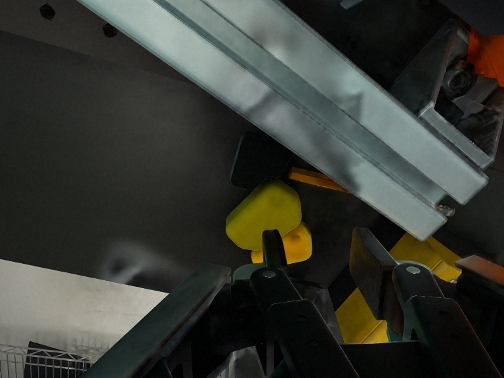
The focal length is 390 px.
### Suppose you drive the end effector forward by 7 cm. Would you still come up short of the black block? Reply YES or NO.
NO

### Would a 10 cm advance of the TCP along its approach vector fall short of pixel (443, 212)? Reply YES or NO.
NO

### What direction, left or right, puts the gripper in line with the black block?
left

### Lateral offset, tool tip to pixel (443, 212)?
right: 8.4 cm

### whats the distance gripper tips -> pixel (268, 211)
about 4.2 cm

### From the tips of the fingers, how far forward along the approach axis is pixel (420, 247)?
about 1.8 cm

